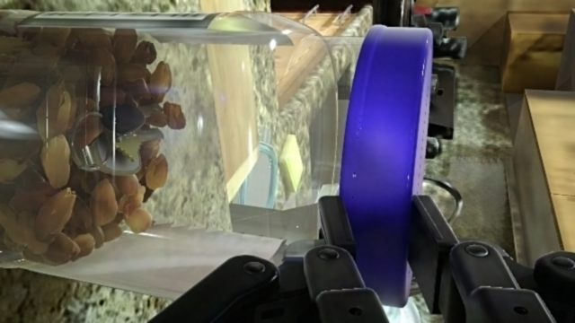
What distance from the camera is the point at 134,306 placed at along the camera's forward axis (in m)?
0.358

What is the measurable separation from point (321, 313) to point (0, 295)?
211 mm

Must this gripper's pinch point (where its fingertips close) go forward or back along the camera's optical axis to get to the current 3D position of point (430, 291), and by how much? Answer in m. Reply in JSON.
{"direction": "back", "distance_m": 0.031}

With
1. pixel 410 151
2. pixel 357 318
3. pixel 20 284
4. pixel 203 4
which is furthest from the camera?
pixel 203 4

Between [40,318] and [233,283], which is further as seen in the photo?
[40,318]

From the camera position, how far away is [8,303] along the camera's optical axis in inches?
9.88

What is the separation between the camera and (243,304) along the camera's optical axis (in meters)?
0.109

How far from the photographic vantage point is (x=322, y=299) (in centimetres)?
9.9

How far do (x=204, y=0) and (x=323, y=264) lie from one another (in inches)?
21.54

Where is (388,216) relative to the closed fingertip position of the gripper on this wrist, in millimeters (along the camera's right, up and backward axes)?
(3, 3, 10)

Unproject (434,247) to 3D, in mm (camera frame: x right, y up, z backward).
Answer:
(39, -23, -135)

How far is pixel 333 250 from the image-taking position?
12.5 centimetres

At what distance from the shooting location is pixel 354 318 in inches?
3.64

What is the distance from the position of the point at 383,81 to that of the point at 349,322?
0.311ft

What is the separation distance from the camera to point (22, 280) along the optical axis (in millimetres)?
258

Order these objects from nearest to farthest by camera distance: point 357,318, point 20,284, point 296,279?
1. point 357,318
2. point 296,279
3. point 20,284

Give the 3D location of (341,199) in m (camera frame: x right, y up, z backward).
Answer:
(0.017, -0.012, -0.160)

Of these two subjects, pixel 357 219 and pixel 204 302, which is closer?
pixel 204 302

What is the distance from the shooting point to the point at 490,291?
0.327 ft

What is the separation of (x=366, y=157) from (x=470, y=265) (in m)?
0.052

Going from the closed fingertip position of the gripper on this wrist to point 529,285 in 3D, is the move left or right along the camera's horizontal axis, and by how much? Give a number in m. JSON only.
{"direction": "right", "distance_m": 0.028}

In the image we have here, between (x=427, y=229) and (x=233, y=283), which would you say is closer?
(x=233, y=283)

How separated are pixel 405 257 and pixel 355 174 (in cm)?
3.3

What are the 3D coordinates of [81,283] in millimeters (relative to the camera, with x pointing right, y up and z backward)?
(-123, -73, -302)

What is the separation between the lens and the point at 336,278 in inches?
4.45

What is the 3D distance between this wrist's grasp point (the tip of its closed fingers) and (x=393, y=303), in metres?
0.038

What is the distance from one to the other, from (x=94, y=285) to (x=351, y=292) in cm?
25.6
